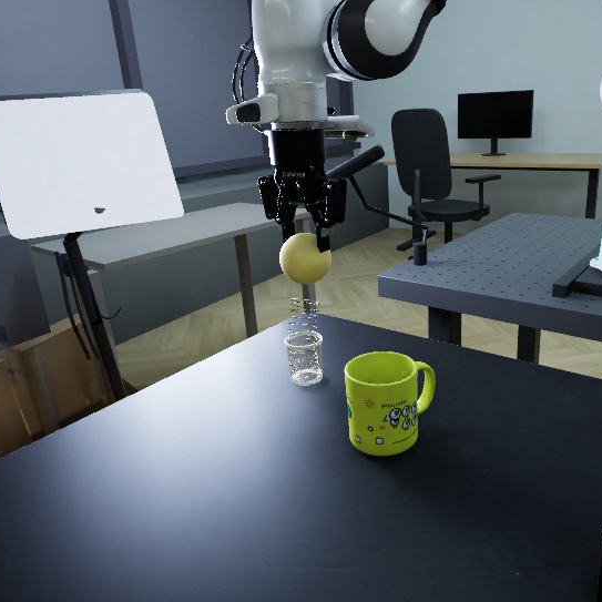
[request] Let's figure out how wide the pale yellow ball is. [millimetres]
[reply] 72 mm
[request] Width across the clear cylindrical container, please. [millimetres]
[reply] 48 mm
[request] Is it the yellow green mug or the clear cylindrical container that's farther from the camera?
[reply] the clear cylindrical container
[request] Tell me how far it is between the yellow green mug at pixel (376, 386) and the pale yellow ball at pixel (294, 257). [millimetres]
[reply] 235 mm
